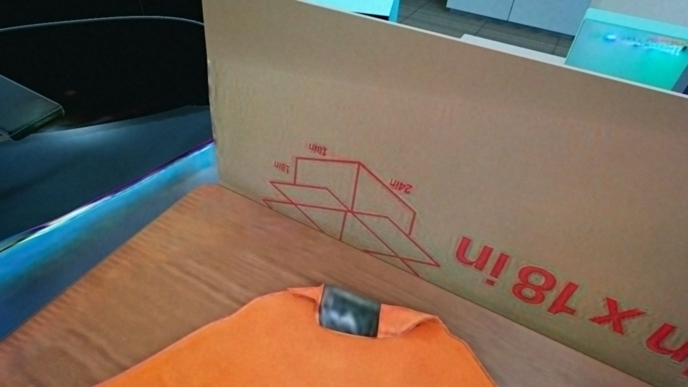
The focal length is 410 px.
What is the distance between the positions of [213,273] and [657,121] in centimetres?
27.6

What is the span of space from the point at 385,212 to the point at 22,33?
685 mm

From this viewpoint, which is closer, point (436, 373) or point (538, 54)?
point (436, 373)

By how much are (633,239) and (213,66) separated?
0.293m

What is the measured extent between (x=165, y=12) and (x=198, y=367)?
89.8 centimetres

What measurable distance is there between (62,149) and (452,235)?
73.4cm

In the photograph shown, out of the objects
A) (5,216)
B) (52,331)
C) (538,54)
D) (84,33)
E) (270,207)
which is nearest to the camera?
(52,331)

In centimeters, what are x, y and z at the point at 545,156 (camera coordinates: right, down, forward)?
(10.9, -2.0, 22.2)

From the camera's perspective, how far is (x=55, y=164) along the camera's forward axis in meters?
0.695

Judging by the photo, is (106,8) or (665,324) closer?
(665,324)

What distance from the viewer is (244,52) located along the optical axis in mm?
287

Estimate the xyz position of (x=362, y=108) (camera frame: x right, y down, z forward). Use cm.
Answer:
(1.2, -5.4, 26.3)

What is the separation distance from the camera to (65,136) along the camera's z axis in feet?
2.482

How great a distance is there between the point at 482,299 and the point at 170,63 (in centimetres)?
69.5

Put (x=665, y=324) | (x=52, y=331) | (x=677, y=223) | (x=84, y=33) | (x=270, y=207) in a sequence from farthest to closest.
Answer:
1. (x=84, y=33)
2. (x=270, y=207)
3. (x=52, y=331)
4. (x=665, y=324)
5. (x=677, y=223)

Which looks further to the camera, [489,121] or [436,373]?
[436,373]

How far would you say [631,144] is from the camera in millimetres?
199

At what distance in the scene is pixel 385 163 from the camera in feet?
0.903

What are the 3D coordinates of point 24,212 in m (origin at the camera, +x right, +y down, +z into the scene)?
(-0.474, 0.028, 0.611)

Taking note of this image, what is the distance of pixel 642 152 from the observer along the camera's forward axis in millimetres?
199

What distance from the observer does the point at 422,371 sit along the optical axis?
250mm

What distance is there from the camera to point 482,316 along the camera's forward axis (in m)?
0.282

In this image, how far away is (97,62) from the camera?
70.1 cm
